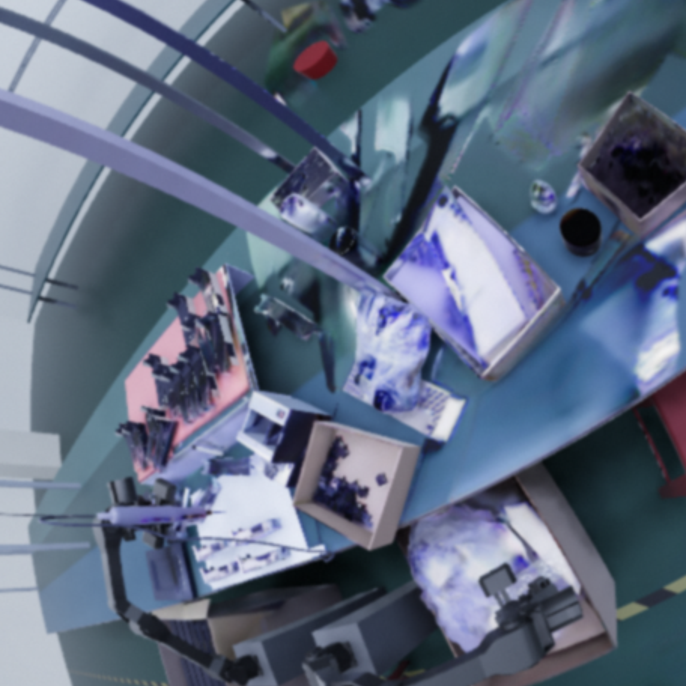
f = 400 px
Depth reading at the surface at (396,336)?
Options: 0.688 meters | 0.419 meters
0.688 meters
Looking at this photo, what's the depth of the brown cardboard box at pixel (376,533)?
Options: 1.273 meters | 0.666 meters
0.666 meters
How far back from the lens is the surface at (343,199)?
Options: 1.010 meters | 0.678 meters | 1.505 meters
1.010 meters
which of the surface at (542,610) and the surface at (345,124) does the camera see from farther away
Options: the surface at (345,124) | the surface at (542,610)
the surface at (345,124)
